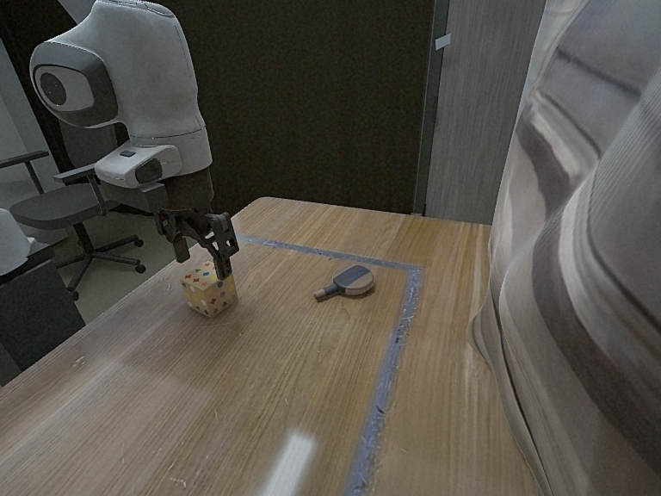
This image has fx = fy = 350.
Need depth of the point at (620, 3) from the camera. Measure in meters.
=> 0.4
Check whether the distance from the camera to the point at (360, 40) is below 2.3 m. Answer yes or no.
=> yes
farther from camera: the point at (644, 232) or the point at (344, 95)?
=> point at (344, 95)
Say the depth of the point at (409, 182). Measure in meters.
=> 2.1
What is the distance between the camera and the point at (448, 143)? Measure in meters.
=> 1.9
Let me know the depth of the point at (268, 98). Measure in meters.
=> 2.1
